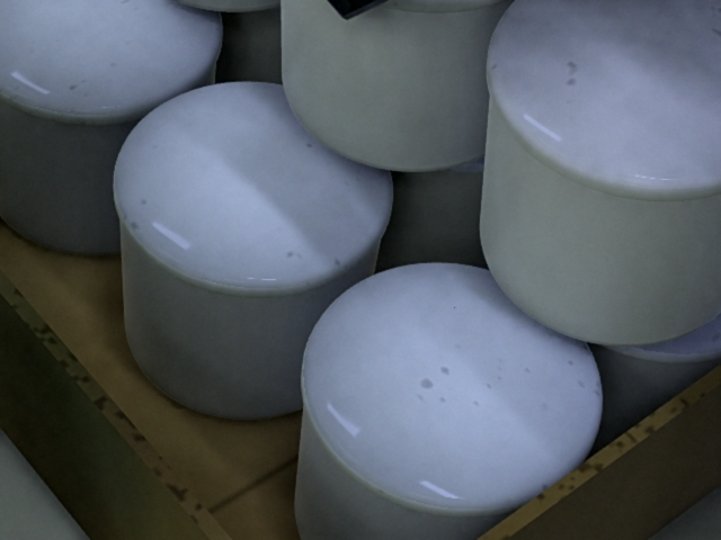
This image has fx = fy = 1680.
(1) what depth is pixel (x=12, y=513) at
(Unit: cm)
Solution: ~56.6 centimeters
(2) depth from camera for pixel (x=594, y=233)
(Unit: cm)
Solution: ~47.6 centimeters
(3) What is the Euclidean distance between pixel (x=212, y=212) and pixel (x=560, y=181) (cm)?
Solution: ~12.5 centimeters
